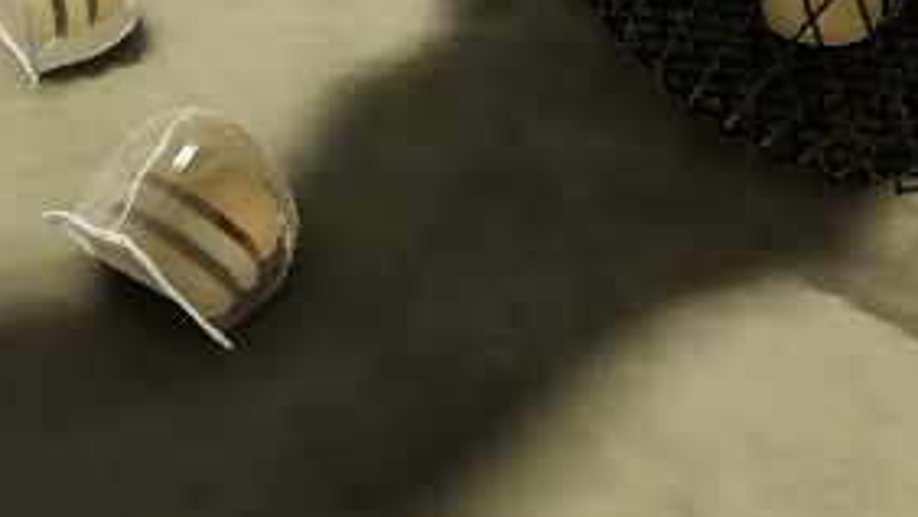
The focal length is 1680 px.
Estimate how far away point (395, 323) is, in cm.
27.9
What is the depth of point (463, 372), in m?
0.271
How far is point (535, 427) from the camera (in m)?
0.262
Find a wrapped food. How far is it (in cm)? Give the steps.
Position in the image: (183, 170)
Edges: (114, 152), (283, 276)
Size in pixels = sqrt((283 - 114)^2 + (276 - 152)^2) = 210 px
True size ≈ 3.5 cm
Depth = focal length * true size / size in pixels = 1680 * 3.5 / 210 = 28.0 cm
